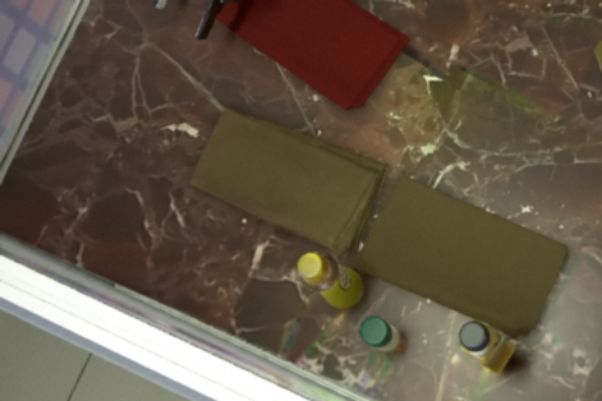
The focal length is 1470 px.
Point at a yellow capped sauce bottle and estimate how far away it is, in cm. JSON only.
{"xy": [347, 282], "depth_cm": 186.1}
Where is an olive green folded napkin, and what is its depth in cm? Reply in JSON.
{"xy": [497, 279], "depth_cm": 190.4}
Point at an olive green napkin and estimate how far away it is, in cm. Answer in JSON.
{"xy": [334, 148], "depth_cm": 197.5}
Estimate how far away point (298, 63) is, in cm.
200.5
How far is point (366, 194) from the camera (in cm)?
194.9
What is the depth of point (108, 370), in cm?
277.4
